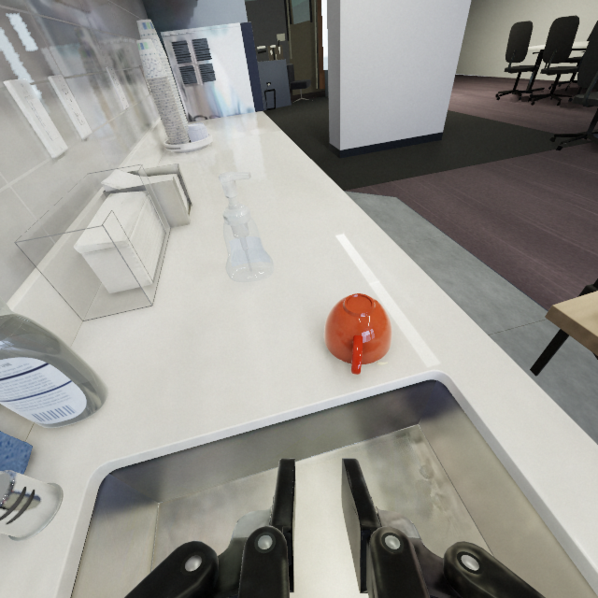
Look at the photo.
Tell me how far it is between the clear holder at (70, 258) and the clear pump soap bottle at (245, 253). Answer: ~25 cm.
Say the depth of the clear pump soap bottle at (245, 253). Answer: ~48 cm.
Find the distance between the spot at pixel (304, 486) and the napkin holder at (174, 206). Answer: ~65 cm.
